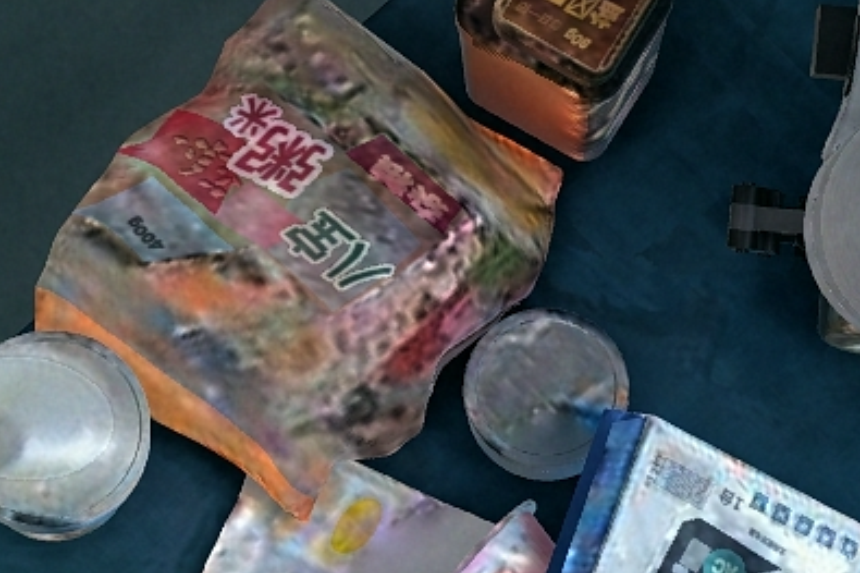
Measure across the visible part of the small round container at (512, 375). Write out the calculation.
Physical size ≈ 6.7 cm
Opposite edges: (492, 457), (591, 322)
Apparent size = √((591 − 492)² + (457 − 322)²) = 167 px
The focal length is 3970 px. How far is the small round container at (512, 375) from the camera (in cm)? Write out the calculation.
Distance from the camera = focal length × physical size ÷ apparent size = 3970 × 6.7 ÷ 167 = 159.3 cm
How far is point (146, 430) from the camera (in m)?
1.531
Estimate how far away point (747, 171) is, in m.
1.636
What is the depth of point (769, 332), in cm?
161.9
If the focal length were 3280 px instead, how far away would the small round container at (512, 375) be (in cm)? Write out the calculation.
Distance from the camera = focal length × physical size ÷ apparent size = 3280 × 6.7 ÷ 167 = 131.6 cm
